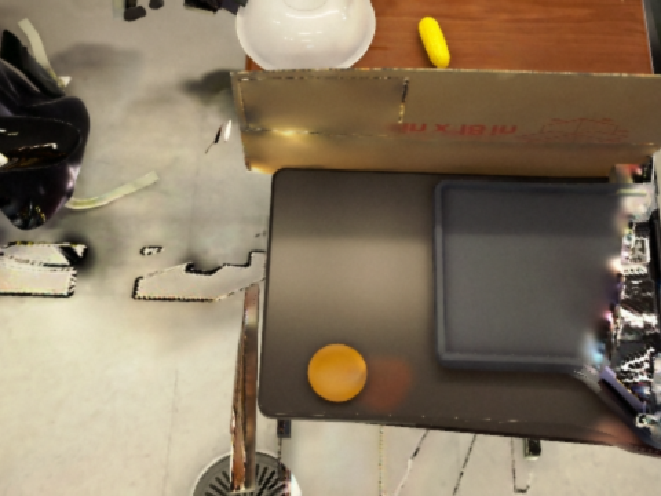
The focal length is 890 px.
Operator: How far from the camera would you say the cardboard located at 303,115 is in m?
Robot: 1.22
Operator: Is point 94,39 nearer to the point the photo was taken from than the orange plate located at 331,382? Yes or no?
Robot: no
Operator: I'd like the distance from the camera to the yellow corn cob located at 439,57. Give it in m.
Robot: 1.29
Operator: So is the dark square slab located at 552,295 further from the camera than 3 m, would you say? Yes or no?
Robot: no
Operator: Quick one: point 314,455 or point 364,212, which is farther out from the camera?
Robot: point 314,455
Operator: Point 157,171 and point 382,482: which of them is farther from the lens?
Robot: point 157,171
